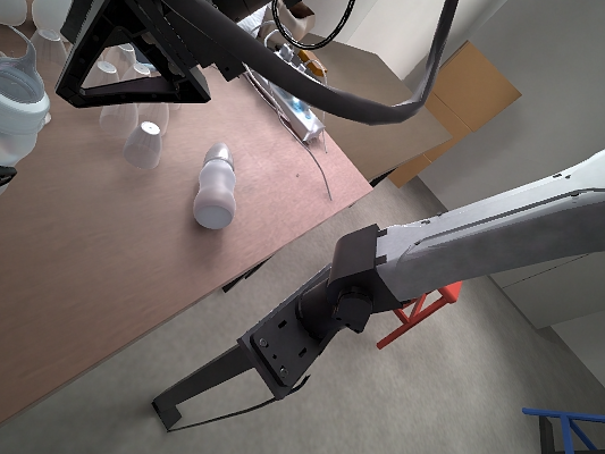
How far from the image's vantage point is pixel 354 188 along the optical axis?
2.255ft

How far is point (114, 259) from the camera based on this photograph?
0.297 metres

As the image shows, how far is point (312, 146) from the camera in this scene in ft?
2.230

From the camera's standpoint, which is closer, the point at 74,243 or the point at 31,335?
the point at 31,335

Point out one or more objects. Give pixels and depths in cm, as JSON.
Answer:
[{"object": "translucent cap", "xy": [137, 151], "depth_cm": 35.7}, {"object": "bottle", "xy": [216, 204], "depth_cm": 35.1}, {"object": "teat", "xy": [30, 89], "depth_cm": 16.7}]

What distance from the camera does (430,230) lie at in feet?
0.900

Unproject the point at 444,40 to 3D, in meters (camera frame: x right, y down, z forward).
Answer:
(0.055, -0.073, 0.121)

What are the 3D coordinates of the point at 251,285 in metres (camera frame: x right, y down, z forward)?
(-0.221, 0.250, 1.277)

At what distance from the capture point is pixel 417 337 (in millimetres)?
1762

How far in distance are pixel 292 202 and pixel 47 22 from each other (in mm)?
424

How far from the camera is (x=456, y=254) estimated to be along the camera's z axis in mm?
258

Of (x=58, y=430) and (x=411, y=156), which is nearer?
(x=58, y=430)

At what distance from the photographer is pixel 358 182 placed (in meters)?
0.716

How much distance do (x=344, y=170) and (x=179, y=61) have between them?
1.901 ft

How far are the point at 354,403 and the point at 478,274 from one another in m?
1.221

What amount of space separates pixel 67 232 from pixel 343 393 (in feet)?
4.133

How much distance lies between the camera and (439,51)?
11.8 centimetres

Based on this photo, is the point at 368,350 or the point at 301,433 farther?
the point at 368,350
